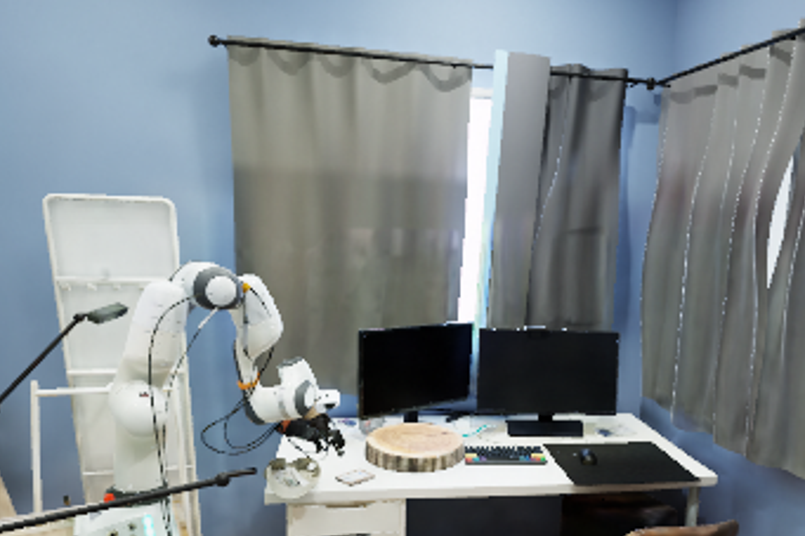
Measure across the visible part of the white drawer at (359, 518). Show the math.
Actual span ≈ 32.1 cm
Opposite edges: (293, 522), (398, 516)
Apparent span = sqrt((398 - 293)^2 + (522 - 516)^2) = 105 px
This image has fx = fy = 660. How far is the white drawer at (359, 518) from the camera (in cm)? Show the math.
Distance from the camera = focal length * actual span / apparent span = 660 * 32.1 / 105 = 201.8 cm
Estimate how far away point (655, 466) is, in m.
2.326
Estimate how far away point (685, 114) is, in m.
2.551
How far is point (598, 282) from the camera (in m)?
2.731
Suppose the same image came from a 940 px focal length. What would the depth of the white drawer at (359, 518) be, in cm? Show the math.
Distance from the camera = focal length * actual span / apparent span = 940 * 32.1 / 105 = 287.4 cm
